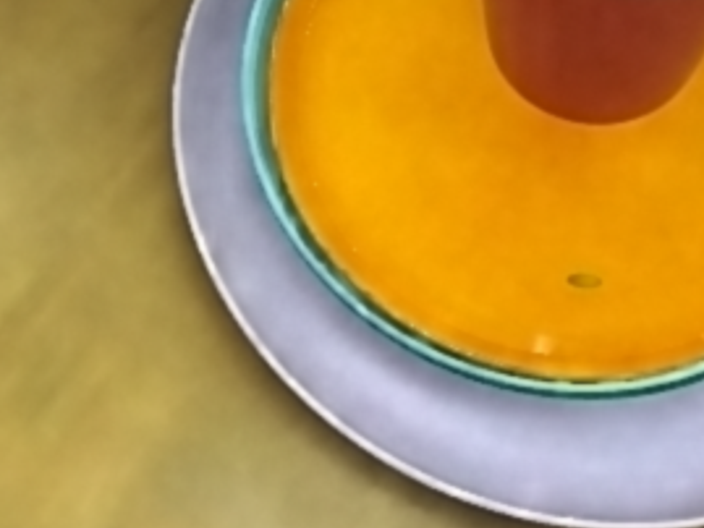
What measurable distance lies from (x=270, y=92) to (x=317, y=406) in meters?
0.092

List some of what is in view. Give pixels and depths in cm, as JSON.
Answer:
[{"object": "light blue plate", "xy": [297, 228], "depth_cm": 35.6}]

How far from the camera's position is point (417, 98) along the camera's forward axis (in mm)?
378

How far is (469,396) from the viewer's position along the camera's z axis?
0.360 m

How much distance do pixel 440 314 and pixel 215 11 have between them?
11.7cm

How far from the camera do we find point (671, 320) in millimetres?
353

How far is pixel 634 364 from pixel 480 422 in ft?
0.147

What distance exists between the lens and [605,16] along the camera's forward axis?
27.2 cm

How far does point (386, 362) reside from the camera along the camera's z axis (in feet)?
1.190

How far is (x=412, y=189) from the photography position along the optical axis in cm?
36.8

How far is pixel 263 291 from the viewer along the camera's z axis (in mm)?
368

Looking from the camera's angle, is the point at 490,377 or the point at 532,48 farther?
the point at 490,377

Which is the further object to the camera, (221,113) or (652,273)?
(221,113)

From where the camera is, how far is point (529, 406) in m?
0.360

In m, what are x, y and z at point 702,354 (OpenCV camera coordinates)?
(0.093, 0.024, 0.343)

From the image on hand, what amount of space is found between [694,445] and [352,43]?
151 mm

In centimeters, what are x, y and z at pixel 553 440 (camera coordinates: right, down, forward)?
(5.5, 4.8, 35.7)

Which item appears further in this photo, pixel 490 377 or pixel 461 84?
pixel 461 84
